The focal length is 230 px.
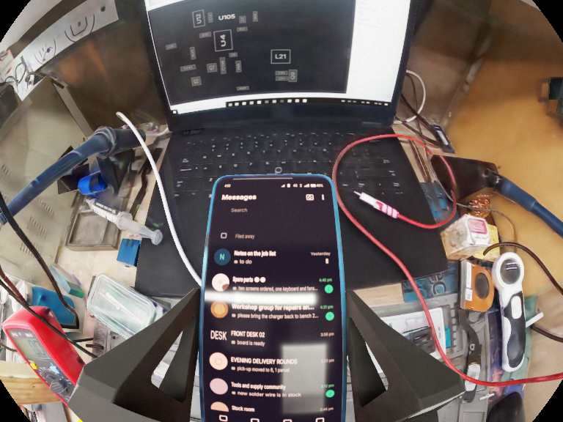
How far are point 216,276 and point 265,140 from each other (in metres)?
0.208

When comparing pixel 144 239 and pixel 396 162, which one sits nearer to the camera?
pixel 144 239

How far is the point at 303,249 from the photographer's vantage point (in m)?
0.122

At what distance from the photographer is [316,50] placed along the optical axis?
0.712 ft

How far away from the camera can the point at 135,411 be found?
0.042 m

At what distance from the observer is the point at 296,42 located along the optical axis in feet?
0.689

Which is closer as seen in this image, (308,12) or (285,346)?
(285,346)

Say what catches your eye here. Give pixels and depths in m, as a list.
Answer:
- flux paste syringe (115, 215): 0.219 m
- black smartphone (281, 248): 0.123 m
- blue soldering iron handle (51, 174): 0.108 m

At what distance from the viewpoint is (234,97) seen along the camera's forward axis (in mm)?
262

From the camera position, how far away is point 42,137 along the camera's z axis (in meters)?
0.175

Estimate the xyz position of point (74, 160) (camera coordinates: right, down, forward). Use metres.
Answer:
(-0.178, -0.043, 0.133)

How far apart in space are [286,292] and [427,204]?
0.707ft

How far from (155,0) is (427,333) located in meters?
0.429

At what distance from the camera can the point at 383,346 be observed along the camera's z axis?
0.065 m

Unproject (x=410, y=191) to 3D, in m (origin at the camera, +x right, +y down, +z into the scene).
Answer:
(0.156, -0.023, 0.241)

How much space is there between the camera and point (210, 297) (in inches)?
4.38

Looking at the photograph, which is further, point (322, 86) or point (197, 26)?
point (322, 86)

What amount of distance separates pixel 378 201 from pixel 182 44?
288 millimetres
